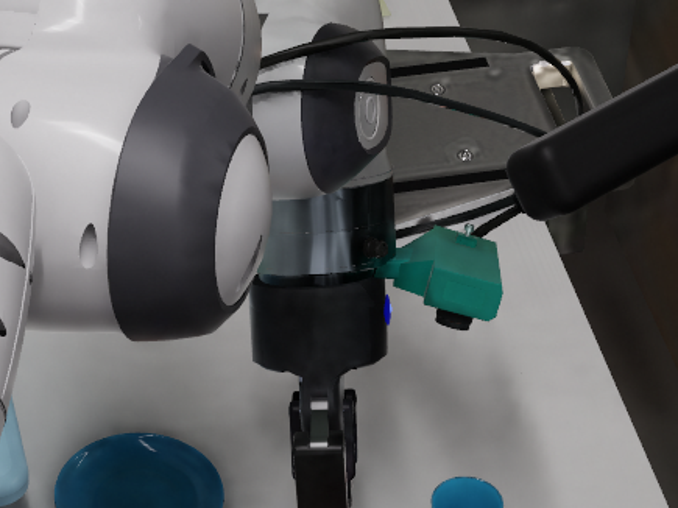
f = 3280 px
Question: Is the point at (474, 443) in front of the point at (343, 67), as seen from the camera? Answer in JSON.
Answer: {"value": false}

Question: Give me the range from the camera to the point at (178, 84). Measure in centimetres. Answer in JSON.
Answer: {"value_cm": 127}

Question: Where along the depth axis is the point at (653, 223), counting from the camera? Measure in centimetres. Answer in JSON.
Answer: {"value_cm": 296}

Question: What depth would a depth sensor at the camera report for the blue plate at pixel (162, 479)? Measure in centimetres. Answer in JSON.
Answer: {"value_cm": 191}

